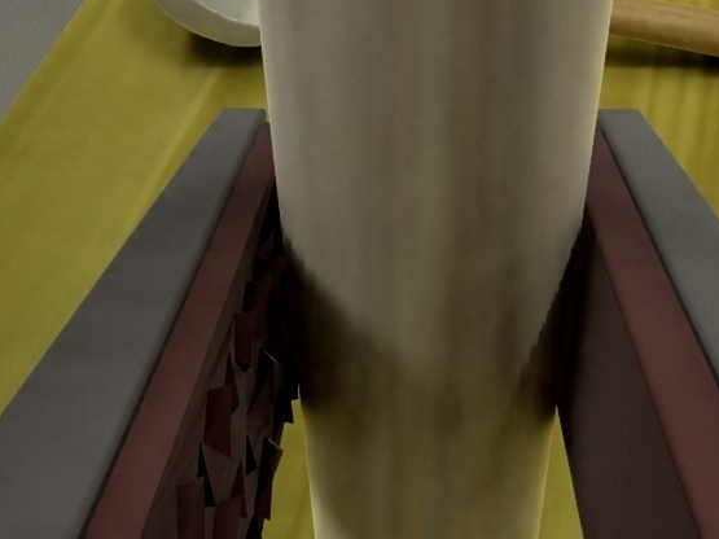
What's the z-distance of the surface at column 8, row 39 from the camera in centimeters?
181.7 cm.
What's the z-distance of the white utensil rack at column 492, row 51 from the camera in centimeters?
5.8 cm.
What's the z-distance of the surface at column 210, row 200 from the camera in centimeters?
7.5 cm.
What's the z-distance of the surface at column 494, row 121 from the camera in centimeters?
6.1 cm.
